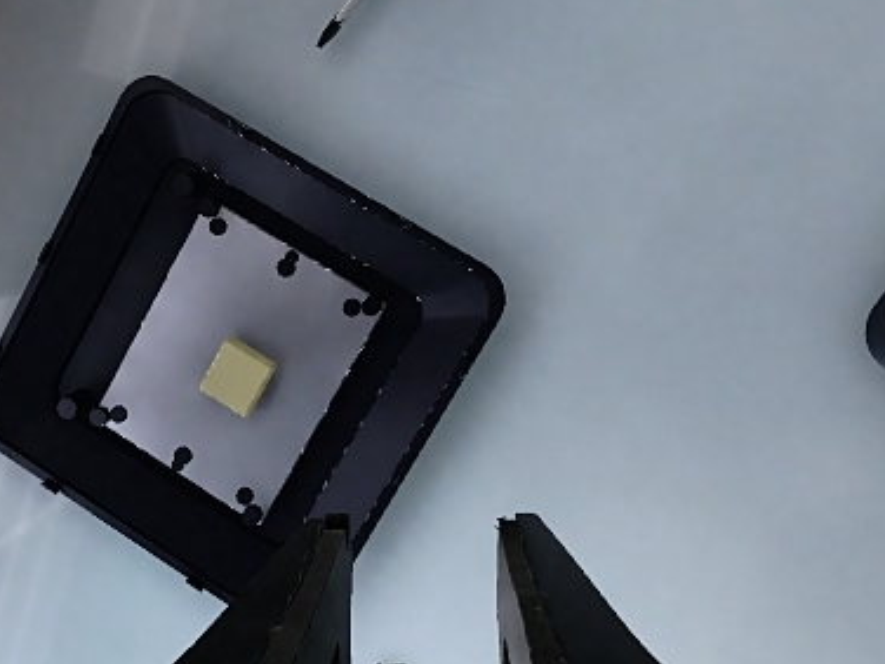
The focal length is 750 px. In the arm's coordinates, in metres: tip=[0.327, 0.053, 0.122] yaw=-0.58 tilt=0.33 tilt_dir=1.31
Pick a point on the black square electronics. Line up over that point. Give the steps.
Black square electronics: at (137, 370)
Where the gripper would land: (472, 370)
Gap right in the picture ≈ -0.085 m
Gap up in the picture ≈ 0.000 m
Picture right, in the arm's axes = (cos(yaw), sin(yaw)) = (cos(-0.58), sin(-0.58)) = (0.836, -0.548)
Picture up, in the arm's axes = (-sin(yaw), cos(yaw)) = (0.548, 0.836)
Move = gap right × picture right + gap up × picture up = -0.085 × (0.836, -0.548) + 0.000 × (0.548, 0.836) = (-0.071, 0.047) m
Target = tip + move = (0.327, 0.053) + (-0.071, 0.047) = (0.256, 0.100) m
Distance to move = √((-0.071)² + 0.047²) = 0.085 m
Lined up before the move (within 0.02 m)? 0.085 ≥ 0.02, so no
